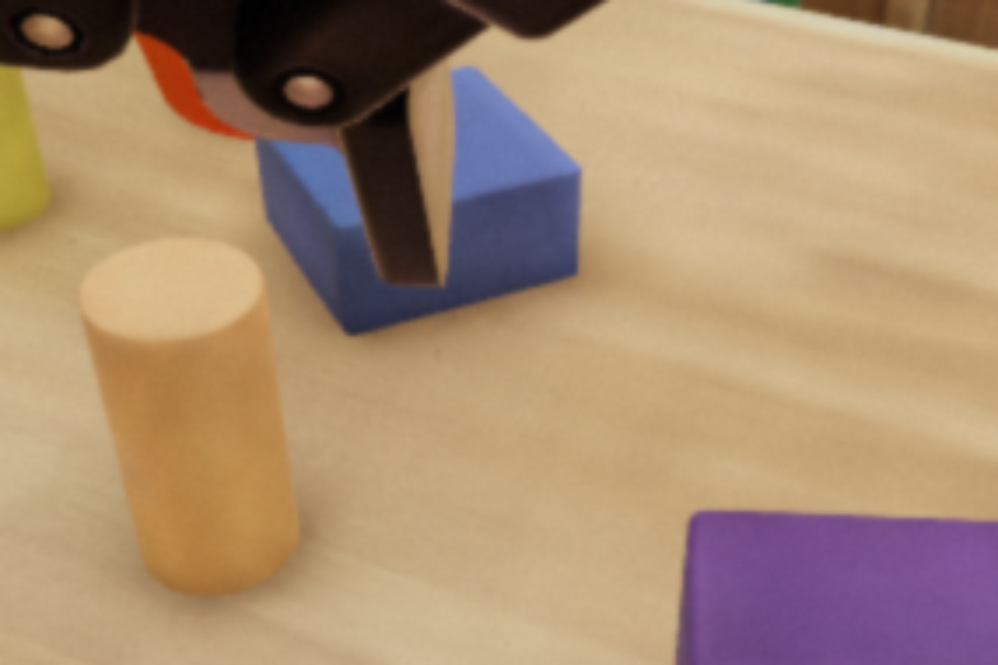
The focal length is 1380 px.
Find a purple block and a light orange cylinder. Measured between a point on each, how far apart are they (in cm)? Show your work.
Purple block: at (957, 642), depth ≈ 22.0 cm
Light orange cylinder: at (169, 344), depth ≈ 27.7 cm
Offset across the image ≈ 15.2 cm
Depth offset = 27.7 - 22.0 = 5.7 cm
Total distance = sqrt(offset across the image^2 + depth offset^2) = sqrt(15.2^2 + 5.7^2) = 16.2 cm
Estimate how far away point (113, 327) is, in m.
0.278
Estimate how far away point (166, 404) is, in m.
0.287
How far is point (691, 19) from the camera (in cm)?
57.6
